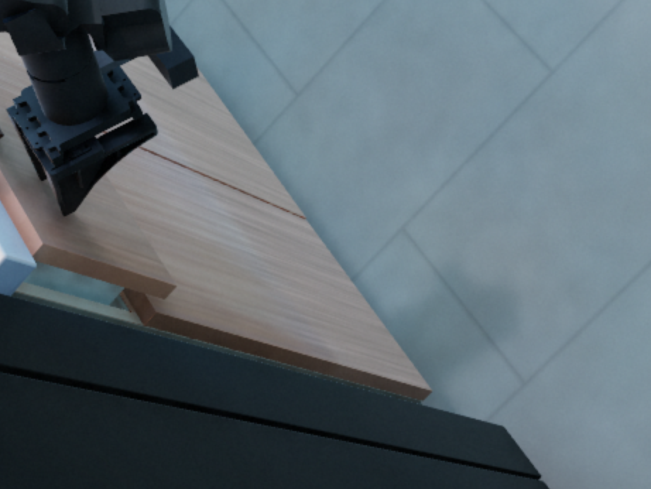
Query: Does the gap between the lens and point (401,69) exceed 1.2 m? (Y/N)
Result: Y
Query: Does the gap between the lens and point (421,478) exceed 1 m? (Y/N)
Result: Y
Query: Does the gap between the lens and point (542,355) exceed 1 m? (Y/N)
Result: Y
Query: Does the gap between the lens and point (322,368) exceed 0.8 m? (Y/N)
Result: Y
Query: Does the gap between the lens and point (112,34) exceed 2 m? (Y/N)
Result: N
